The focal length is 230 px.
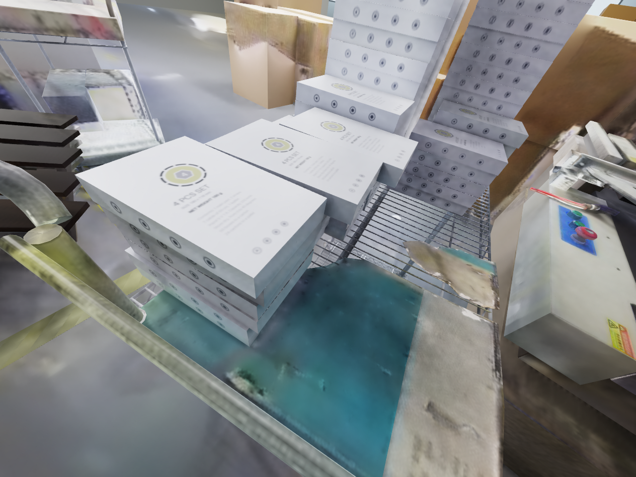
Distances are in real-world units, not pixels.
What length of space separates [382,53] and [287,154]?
0.308 m

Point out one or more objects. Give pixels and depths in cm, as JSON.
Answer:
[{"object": "white box", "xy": [384, 148], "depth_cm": 33.2}]

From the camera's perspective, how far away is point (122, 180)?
0.202 meters

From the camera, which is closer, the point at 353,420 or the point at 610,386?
the point at 353,420

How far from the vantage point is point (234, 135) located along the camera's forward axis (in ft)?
0.955

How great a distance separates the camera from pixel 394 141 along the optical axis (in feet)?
1.163

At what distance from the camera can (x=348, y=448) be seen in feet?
0.764

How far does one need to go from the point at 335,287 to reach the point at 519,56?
0.651m

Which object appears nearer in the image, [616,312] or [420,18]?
[420,18]

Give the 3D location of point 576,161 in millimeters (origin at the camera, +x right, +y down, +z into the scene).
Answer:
(826, -247, 730)

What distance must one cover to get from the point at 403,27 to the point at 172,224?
18.47 inches

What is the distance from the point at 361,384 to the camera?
0.274 m

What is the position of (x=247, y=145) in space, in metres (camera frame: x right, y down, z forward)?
(-0.086, -0.113, 0.278)

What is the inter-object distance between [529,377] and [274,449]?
0.837 m

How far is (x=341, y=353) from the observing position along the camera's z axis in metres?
0.295

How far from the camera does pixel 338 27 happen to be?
422 millimetres

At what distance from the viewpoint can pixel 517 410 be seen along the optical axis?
1.863 feet

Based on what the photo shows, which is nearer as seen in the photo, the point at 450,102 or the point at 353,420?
the point at 353,420
